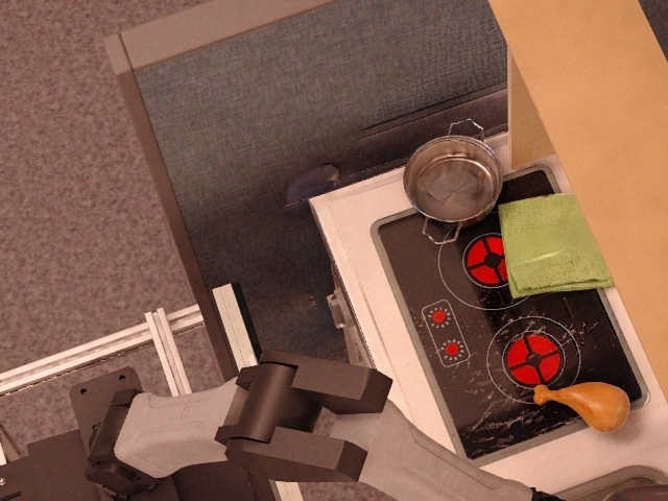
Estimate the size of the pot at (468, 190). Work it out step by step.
True span ≈ 10.3 cm
Opposite edges: (415, 210), (494, 151)
Apparent span = √((494 - 415)² + (210 - 151)²) = 99 px
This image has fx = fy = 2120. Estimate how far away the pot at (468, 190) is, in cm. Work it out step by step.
Depth = focal length · true span / apparent span = 2120 · 10.3 / 99 = 220.6 cm
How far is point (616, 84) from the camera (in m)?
1.72
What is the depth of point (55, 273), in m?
2.87
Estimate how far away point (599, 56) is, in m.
1.73
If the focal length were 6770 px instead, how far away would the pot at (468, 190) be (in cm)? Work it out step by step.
Depth = focal length · true span / apparent span = 6770 · 10.3 / 99 = 704.4 cm
